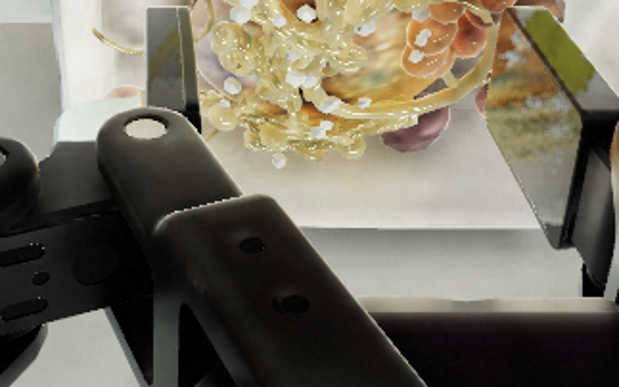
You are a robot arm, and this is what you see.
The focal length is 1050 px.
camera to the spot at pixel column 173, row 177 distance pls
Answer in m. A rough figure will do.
0.11
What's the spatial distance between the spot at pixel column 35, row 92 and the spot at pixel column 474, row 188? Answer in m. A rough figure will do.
0.11
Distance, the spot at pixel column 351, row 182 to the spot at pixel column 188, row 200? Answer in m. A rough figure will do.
0.12
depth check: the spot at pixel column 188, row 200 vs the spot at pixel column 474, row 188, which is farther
spot at pixel column 474, row 188
